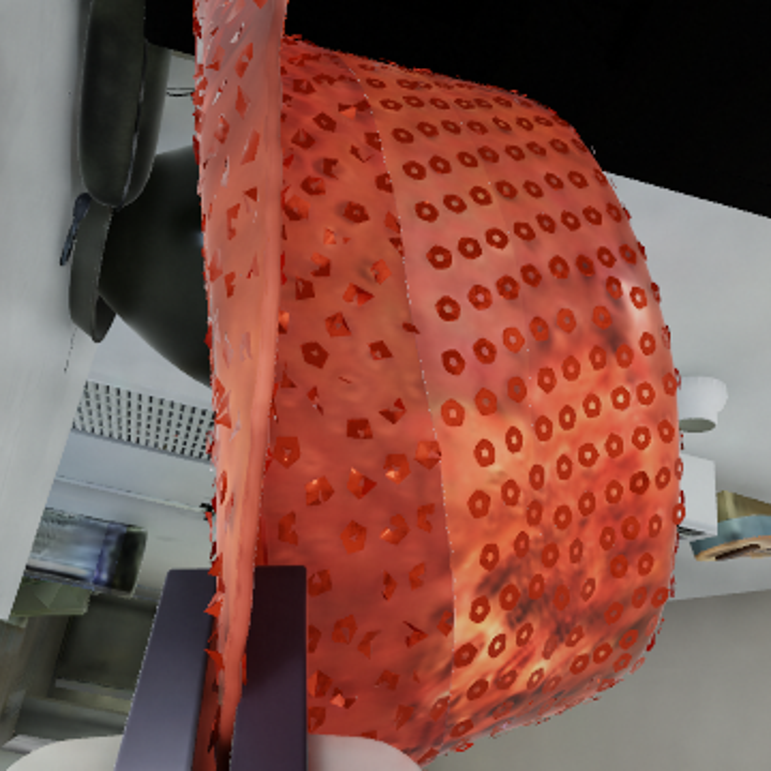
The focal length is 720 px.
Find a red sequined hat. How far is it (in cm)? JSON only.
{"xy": [416, 352], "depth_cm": 12.2}
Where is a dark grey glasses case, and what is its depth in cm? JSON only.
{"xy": [112, 46], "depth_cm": 38.5}
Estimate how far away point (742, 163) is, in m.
0.390
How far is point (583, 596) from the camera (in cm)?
13.6
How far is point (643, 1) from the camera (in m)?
0.313
